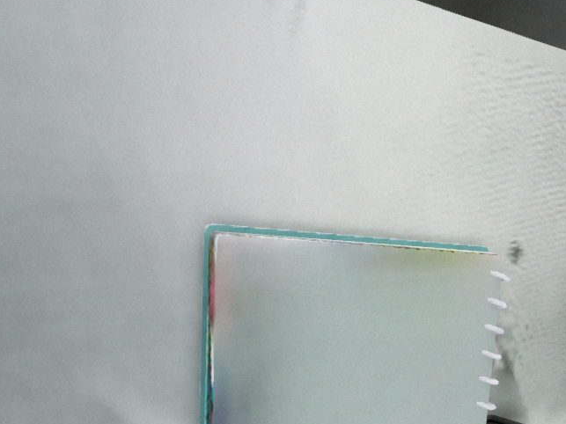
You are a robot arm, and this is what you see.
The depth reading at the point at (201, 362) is thirteen centimetres.
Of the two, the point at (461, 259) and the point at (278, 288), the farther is the point at (461, 259).
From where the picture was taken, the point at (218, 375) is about twelve centimetres away.
